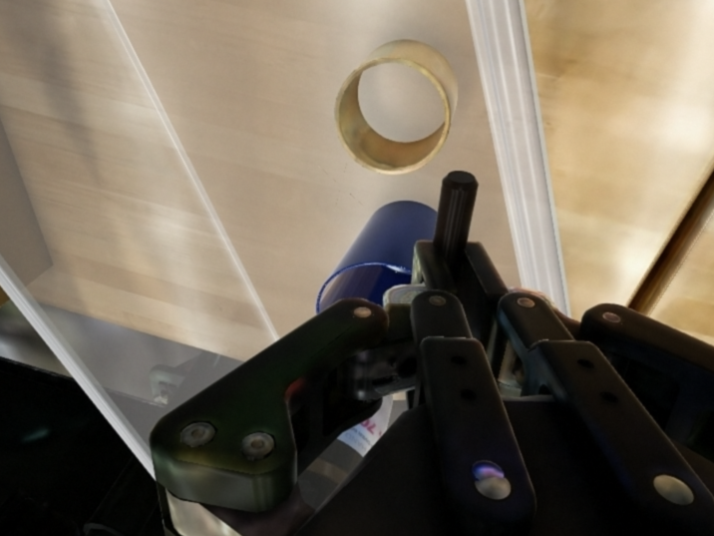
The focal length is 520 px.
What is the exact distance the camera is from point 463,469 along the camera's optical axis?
0.073 m

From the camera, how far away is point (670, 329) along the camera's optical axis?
11.6cm

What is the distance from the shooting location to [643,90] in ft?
0.962

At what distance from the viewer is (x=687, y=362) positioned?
10.6 centimetres

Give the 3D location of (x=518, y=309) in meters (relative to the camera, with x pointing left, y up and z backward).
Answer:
(-0.038, -0.010, -0.122)

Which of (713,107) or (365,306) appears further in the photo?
(713,107)

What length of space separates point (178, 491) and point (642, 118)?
12.48 inches

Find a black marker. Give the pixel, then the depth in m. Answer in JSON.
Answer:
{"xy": [452, 243], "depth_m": 0.153}

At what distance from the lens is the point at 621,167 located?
1.046 ft

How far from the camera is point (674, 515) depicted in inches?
2.66

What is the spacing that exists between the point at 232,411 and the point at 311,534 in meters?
0.025

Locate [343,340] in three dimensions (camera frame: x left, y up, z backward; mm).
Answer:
(3, -15, -108)

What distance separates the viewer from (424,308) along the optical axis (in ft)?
0.392

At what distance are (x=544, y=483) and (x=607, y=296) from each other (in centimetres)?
32.8

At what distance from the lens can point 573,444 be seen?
8.7cm

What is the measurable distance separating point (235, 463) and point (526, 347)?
0.064m

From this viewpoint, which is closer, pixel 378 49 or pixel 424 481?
pixel 424 481

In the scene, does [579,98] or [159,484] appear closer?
[159,484]
